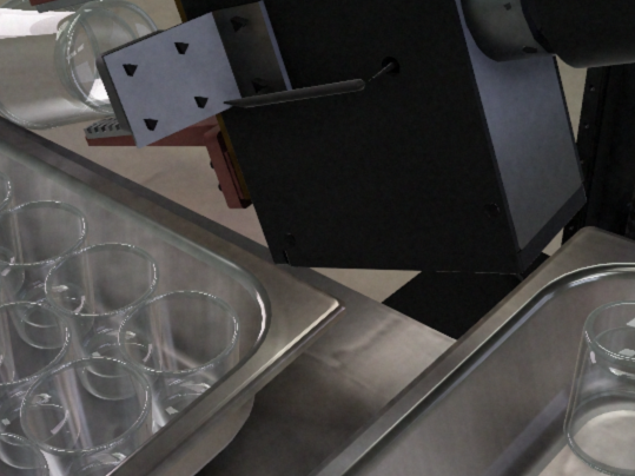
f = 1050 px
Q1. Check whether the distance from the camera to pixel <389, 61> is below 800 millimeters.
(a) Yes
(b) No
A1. a

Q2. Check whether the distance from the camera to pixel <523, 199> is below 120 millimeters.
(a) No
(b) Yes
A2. a

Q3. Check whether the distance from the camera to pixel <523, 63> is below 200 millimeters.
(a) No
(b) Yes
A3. a

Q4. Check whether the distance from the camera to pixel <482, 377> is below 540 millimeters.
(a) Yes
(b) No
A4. a

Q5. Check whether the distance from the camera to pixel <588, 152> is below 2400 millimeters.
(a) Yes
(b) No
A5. a

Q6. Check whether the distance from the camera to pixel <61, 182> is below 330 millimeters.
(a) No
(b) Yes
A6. a

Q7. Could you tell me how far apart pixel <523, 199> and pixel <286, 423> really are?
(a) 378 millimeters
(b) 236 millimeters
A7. b

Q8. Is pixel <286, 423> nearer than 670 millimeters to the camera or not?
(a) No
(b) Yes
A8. b

